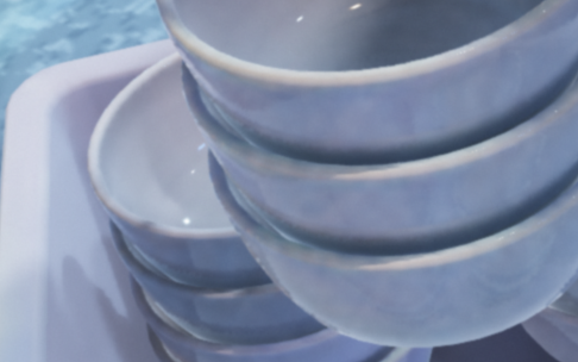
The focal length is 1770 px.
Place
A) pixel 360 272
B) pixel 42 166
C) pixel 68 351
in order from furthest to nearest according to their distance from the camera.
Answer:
pixel 42 166 → pixel 68 351 → pixel 360 272

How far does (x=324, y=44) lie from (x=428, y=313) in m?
0.084

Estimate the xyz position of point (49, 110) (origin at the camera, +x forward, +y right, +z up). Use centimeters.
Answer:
(68.0, -9.1, 2.7)

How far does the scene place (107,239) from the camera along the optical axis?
2.274ft

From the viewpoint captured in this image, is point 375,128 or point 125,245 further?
point 125,245

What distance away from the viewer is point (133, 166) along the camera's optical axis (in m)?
0.649

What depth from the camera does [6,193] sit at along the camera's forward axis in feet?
2.106

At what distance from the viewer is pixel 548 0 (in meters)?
0.397

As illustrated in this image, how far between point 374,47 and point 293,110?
0.080 metres

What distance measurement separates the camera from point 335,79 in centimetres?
39.2

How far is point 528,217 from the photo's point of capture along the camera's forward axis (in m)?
0.435

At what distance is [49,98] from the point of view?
68.3cm

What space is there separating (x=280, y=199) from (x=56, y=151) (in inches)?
10.04

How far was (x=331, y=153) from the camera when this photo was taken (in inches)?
16.29

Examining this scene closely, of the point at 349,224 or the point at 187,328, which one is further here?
the point at 187,328

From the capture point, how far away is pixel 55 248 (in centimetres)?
62.7

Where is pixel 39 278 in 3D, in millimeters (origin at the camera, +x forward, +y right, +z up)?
(605, -84, -33)

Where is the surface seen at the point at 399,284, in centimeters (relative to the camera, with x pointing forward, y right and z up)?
(43.1, 2.7, -2.5)

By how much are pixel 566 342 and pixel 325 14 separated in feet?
0.690

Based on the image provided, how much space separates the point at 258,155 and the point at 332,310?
5.3cm

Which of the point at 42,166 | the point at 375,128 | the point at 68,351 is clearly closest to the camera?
the point at 375,128

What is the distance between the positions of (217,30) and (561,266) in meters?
0.107
